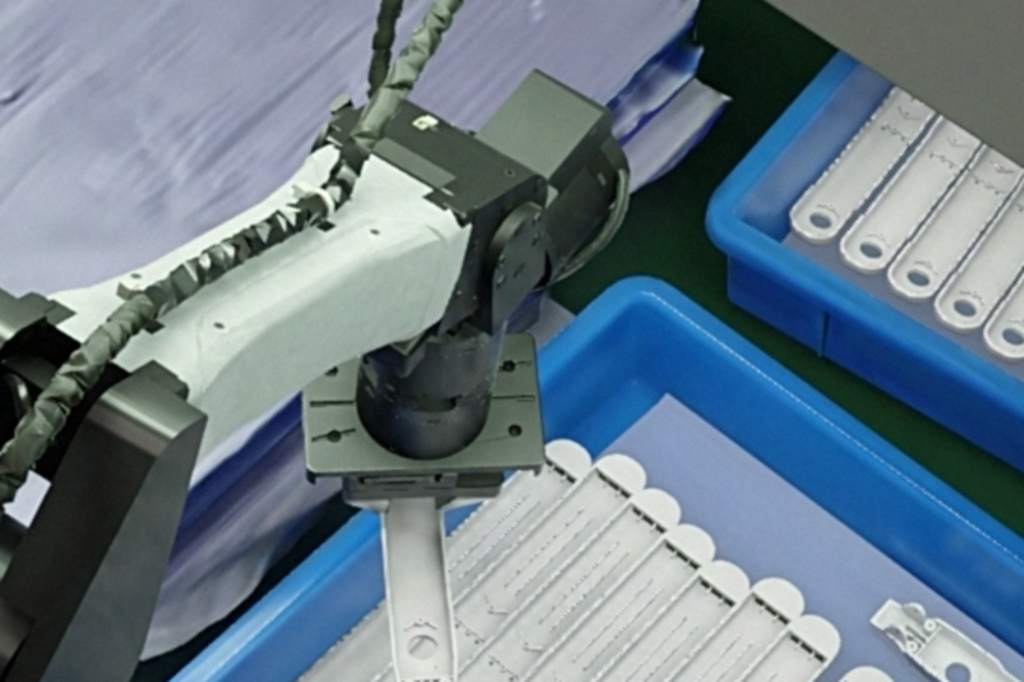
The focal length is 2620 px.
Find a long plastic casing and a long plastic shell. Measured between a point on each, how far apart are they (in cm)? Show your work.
Long plastic casing: pixel (748, 640), depth ≈ 128.8 cm
Long plastic shell: pixel (407, 561), depth ≈ 117.5 cm
Offset in the image plane ≈ 16.4 cm
Depth offset = 128.8 − 117.5 = 11.3 cm
Total distance = √(offset in the image plane² + depth offset²) = √(16.4² + 11.3²) = 19.9 cm
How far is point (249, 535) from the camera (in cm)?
126.8
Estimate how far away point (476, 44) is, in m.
1.395
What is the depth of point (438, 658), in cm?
114.3
